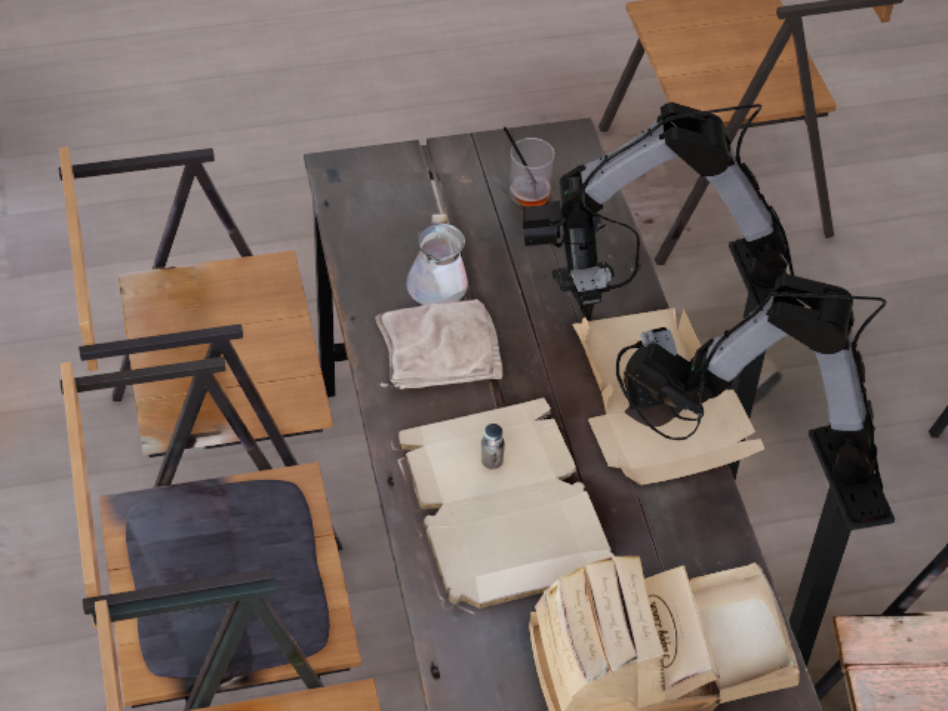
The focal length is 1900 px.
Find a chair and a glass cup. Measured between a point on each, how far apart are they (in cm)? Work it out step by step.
Chair: at (357, 701), depth: about 322.2 cm
Glass cup: at (533, 190), depth: about 361.4 cm
Difference across the image: about 95.3 cm
Depth difference = 361.4 - 322.2 = 39.2 cm
Straight-line distance = sqrt(difference across the image^2 + depth difference^2) = sqrt(95.3^2 + 39.2^2) = 103.0 cm
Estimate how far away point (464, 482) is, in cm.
321.0
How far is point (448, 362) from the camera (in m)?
3.381
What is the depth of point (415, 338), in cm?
341.5
